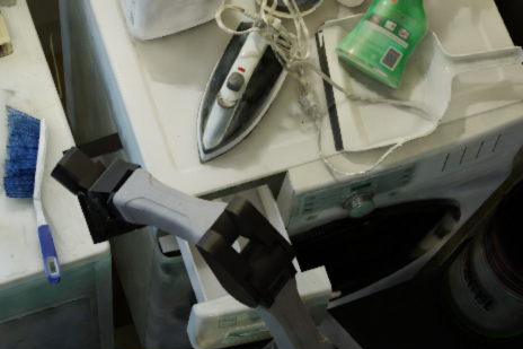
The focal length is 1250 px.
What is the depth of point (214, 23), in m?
2.164
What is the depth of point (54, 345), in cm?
252.8
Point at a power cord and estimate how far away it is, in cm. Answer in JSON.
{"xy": [310, 103], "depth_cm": 209.9}
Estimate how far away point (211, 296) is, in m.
2.126
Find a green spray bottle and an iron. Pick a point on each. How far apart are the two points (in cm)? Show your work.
Green spray bottle: at (377, 31), depth ≈ 209.3 cm
Iron: at (247, 52), depth ≈ 199.9 cm
Difference across the image ≈ 22.9 cm
Depth difference = 209.3 - 199.9 = 9.4 cm
Straight-line distance = √(difference across the image² + depth difference²) = √(22.9² + 9.4²) = 24.8 cm
